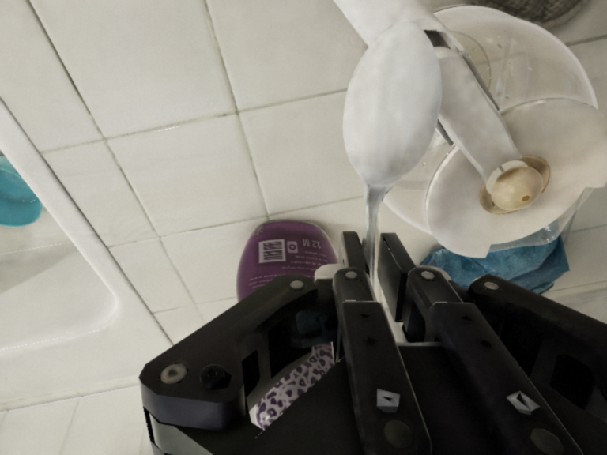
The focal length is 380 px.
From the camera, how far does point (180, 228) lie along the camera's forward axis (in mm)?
387

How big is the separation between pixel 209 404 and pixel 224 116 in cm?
27.6

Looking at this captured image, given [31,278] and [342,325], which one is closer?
[342,325]

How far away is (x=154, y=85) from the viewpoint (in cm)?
29.6

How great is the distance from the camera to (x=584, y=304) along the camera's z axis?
1.744 feet

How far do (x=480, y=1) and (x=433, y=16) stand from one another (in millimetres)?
140

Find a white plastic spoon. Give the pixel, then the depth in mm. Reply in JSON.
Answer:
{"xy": [398, 78], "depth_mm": 117}

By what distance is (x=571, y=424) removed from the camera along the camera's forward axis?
7.6cm

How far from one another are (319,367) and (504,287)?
0.17 meters

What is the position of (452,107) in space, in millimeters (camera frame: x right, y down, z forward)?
(70, -56, 180)

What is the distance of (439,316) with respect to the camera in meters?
0.10

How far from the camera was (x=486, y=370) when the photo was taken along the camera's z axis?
8.1 cm

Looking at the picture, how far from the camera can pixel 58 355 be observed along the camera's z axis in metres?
0.50

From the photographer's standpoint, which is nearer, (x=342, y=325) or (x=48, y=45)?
(x=342, y=325)

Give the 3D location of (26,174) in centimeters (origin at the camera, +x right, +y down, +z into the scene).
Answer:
(-23.8, -4.6, 33.1)

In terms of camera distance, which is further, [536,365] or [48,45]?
[48,45]

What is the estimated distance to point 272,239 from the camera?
36.3 cm

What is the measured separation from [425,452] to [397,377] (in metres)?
0.02
